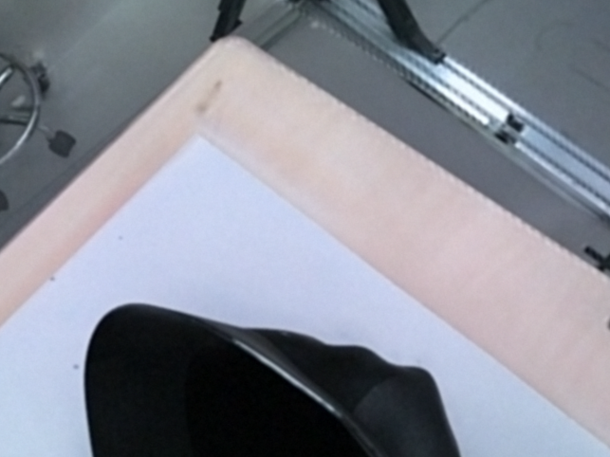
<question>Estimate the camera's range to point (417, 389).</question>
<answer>It's about 0.314m away.</answer>
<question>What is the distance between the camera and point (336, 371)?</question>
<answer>Maybe 0.306m.</answer>
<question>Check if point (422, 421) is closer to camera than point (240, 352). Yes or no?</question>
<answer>Yes.</answer>
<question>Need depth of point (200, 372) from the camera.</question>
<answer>Looks like 0.384m.</answer>
